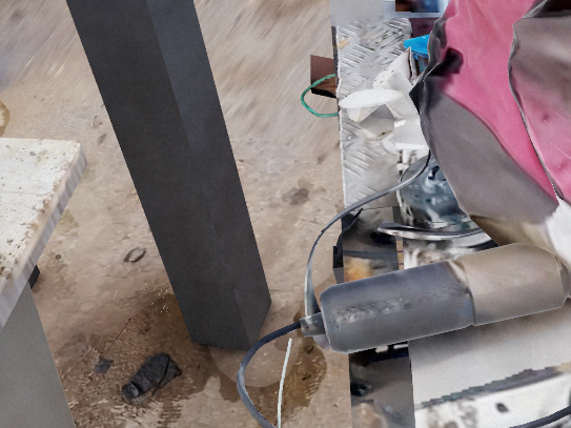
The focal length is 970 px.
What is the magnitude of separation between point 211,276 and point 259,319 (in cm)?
20.9

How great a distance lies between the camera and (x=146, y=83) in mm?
1455

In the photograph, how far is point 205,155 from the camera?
5.215ft

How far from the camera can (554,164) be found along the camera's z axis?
667mm

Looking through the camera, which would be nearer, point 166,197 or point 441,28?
point 441,28

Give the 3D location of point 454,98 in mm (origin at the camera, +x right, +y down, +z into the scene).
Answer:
(134, -91, 769)

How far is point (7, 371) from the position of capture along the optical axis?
1.147m

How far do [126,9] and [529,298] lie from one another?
0.836 meters

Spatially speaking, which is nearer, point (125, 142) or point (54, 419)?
point (54, 419)

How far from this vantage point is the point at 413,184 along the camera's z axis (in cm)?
88.8

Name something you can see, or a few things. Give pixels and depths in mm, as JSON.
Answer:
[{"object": "white fan blade", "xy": [390, 87], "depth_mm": 964}]

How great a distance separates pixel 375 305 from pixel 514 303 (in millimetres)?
103

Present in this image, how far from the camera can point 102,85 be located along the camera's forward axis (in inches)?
58.56

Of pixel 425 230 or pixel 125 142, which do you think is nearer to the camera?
pixel 425 230

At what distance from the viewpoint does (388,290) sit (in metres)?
0.725

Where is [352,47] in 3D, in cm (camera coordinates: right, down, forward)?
(7.7, -18.9, 110.5)

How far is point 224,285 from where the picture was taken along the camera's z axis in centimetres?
177.4

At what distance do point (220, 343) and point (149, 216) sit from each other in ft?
1.184
